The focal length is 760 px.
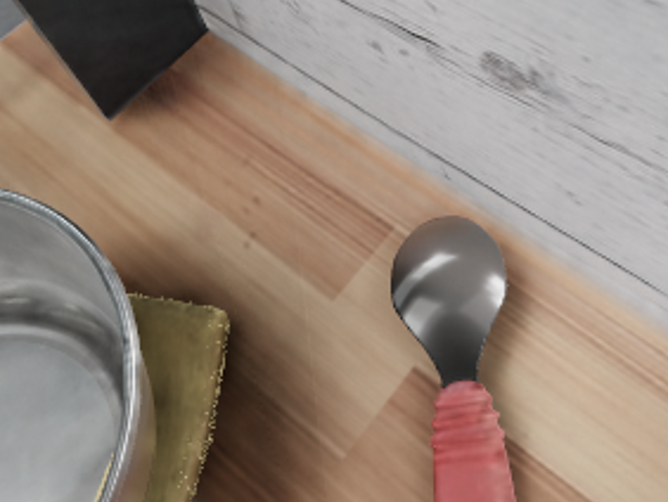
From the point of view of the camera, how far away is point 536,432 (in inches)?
7.98

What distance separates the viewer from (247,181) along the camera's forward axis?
0.822 ft

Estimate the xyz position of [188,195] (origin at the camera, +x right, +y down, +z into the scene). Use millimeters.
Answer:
(-45, -18, 252)

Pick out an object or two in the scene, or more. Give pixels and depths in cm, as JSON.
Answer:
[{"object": "spoon", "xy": [448, 282], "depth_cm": 20.6}]

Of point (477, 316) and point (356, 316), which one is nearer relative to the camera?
point (477, 316)

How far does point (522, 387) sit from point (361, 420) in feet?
0.145

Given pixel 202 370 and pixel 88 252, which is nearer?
pixel 88 252

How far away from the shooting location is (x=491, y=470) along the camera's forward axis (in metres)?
0.192

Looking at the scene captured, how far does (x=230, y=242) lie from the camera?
9.54 inches

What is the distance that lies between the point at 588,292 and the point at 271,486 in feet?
0.329

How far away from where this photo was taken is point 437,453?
197mm

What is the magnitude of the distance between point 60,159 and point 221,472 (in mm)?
118

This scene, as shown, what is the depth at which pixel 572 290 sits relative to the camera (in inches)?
8.50

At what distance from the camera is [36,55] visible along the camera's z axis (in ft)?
0.944

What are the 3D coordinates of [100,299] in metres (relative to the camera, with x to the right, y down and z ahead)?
(-0.057, 0.011, 0.209)

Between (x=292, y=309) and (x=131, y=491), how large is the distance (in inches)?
2.71

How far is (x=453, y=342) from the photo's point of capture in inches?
7.94

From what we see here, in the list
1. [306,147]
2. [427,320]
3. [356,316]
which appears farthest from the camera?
[306,147]
